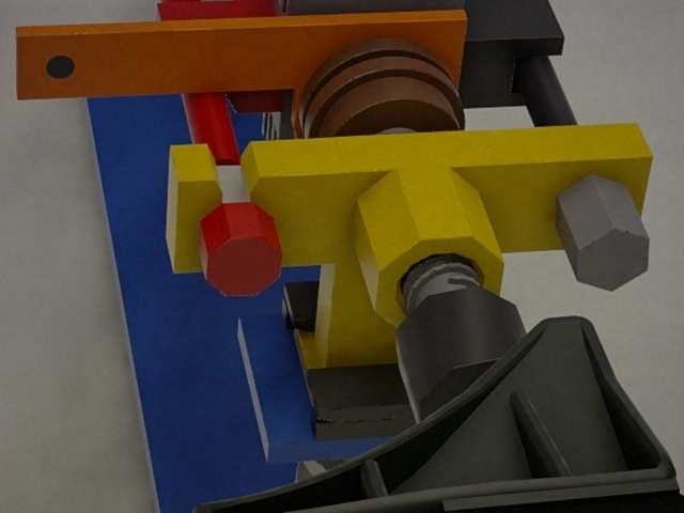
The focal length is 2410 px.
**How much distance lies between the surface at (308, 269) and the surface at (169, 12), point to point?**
0.193m

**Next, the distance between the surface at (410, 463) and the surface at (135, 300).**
0.356m

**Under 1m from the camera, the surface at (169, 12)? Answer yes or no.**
yes

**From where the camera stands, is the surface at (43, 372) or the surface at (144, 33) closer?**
the surface at (144, 33)

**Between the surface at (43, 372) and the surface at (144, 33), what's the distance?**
0.204m

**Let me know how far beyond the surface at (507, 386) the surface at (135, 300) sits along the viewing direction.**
0.317m

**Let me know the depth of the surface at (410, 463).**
0.513m

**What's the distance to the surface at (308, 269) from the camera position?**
0.878m

